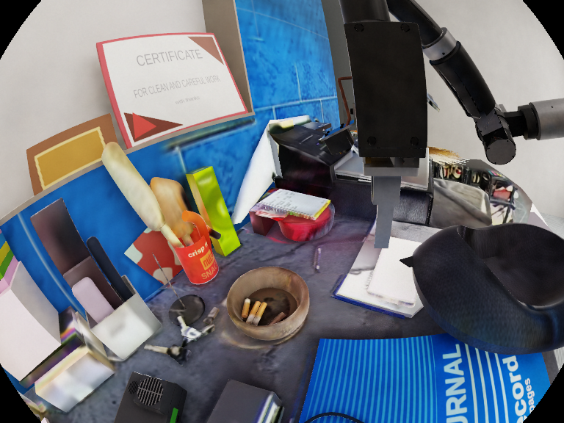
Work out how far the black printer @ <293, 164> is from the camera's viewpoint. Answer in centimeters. About 50.5 cm
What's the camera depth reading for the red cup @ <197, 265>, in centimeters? About 35.0 cm
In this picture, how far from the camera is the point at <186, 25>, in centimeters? About 39.6 cm
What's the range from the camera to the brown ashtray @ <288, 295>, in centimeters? About 30.9 cm
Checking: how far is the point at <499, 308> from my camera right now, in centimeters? About 12.4 cm
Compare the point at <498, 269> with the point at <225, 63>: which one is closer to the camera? The point at <498, 269>
